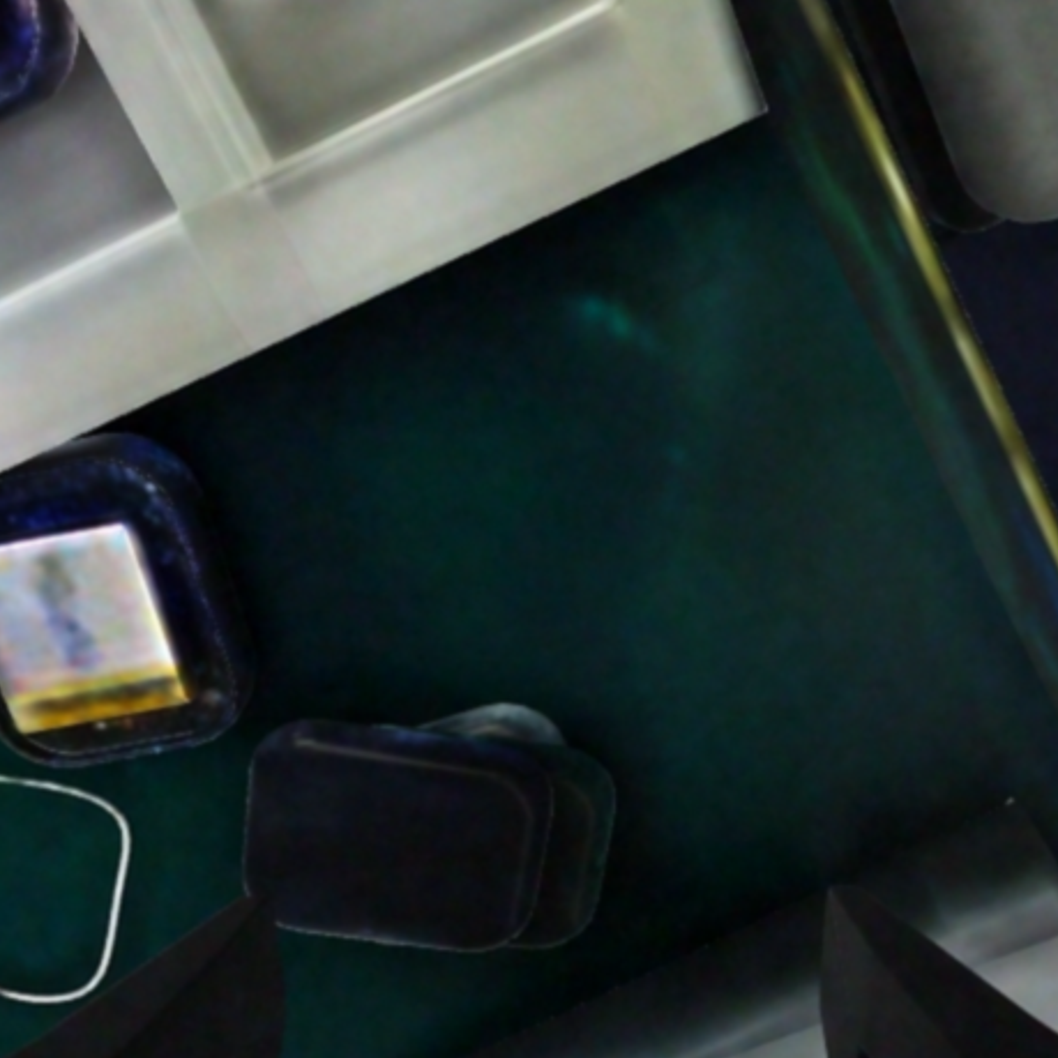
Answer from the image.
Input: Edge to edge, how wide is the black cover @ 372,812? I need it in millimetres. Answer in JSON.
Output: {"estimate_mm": 45}
